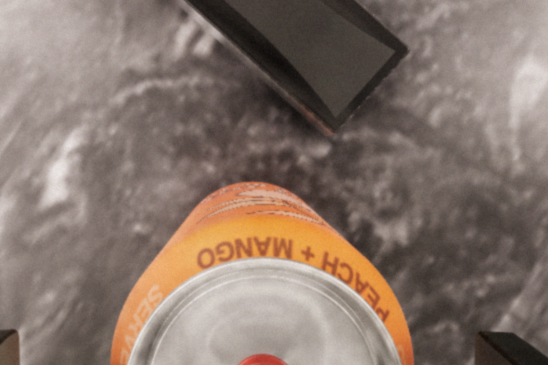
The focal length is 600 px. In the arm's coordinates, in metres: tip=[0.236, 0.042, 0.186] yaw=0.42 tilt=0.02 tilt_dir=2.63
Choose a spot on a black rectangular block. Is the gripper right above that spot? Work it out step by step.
Black rectangular block: at (337, 52)
Spot straight below the gripper: (244, 248)
Error right in the image: about 0.037 m
Error up in the image: about 0.083 m
Image right, in the arm's axes = (cos(yaw), sin(yaw)) = (cos(0.42), sin(0.42)) = (0.913, 0.408)
Image up, in the arm's axes = (-sin(yaw), cos(yaw)) = (-0.408, 0.913)
Move = error right * image right + error up * image up = 0.037 * (0.913, 0.408) + 0.083 * (-0.408, 0.913) = (0.000, 0.091) m
Goal = tip + move = (0.236, 0.042) + (0.000, 0.091) = (0.236, 0.133) m
Distance to move = sqrt(0.000^2 + 0.091^2) = 0.091 m
Lined up (within 0.02 m)? 0.091 >= 0.02, so no
